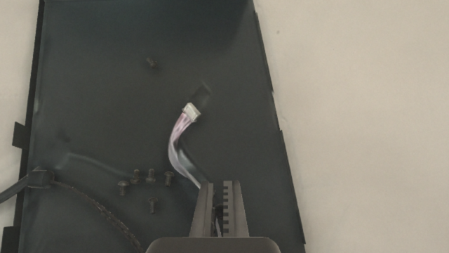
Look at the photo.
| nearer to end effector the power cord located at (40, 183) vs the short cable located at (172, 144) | the short cable |
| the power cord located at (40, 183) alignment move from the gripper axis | 10.8 cm to the left; 1.0 cm down |
